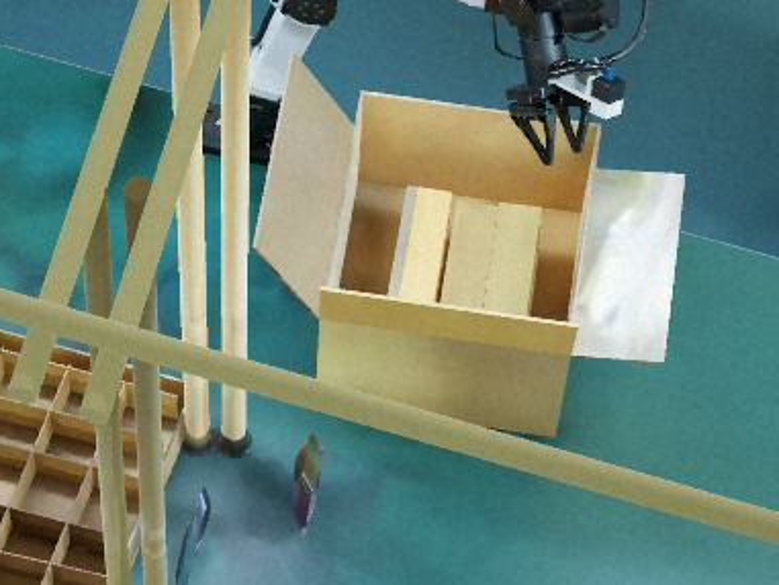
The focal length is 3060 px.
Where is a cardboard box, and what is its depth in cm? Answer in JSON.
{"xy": [407, 268], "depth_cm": 390.5}
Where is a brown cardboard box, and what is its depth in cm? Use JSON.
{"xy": [469, 291], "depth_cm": 389.4}
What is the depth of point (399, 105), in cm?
393.6
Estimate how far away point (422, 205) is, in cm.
395.5
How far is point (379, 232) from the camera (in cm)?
406.5
